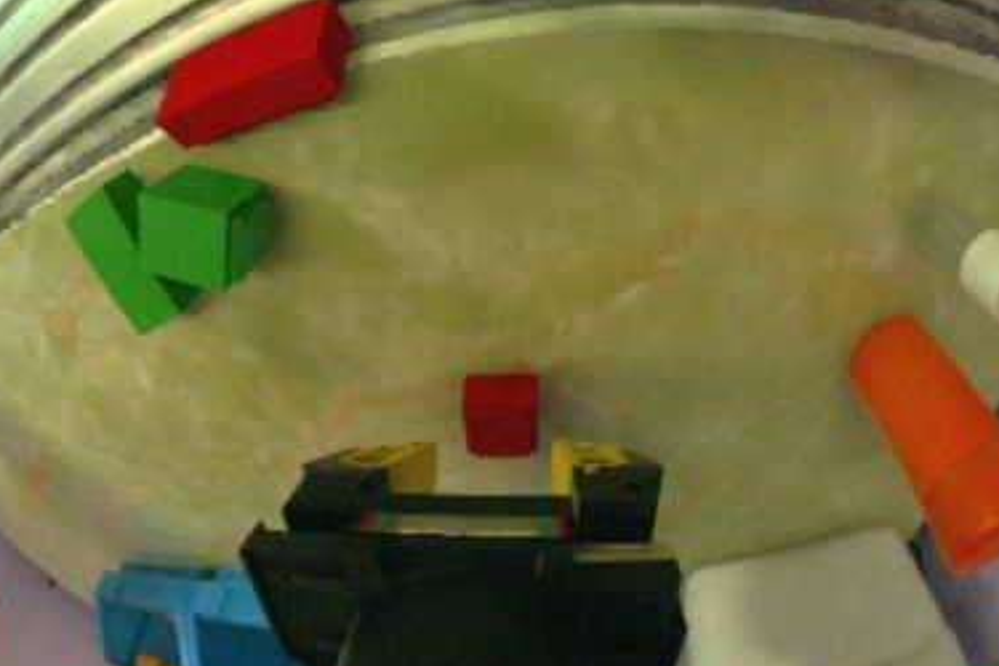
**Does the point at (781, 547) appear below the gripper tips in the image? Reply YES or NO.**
YES

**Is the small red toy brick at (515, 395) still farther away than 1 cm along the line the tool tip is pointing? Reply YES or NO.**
YES

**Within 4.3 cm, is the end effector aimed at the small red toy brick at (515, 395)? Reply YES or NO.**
YES

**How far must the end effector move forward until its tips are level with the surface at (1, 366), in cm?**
approx. 2.7 cm

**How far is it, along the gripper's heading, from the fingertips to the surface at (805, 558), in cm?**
approx. 7.6 cm

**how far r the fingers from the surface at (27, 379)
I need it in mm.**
approx. 331 mm

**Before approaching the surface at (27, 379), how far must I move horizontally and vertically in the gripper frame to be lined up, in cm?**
32.9 cm left, 2.4 cm up

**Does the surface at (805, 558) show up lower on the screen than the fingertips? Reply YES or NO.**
YES

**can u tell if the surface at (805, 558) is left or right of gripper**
right

